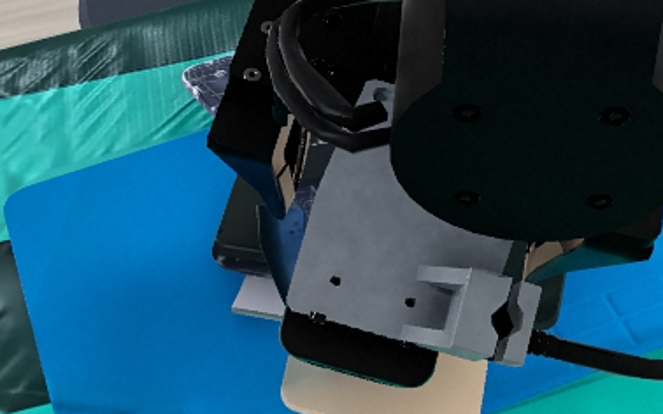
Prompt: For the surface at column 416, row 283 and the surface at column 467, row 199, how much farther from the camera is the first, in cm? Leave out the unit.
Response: 6.6

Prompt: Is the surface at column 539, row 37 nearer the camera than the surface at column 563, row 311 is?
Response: Yes.

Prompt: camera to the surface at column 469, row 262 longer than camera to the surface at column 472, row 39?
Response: Yes.

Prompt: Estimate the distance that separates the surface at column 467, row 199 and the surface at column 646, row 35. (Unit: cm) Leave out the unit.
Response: 5.5

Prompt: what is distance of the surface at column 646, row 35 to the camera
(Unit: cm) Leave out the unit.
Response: 18.5

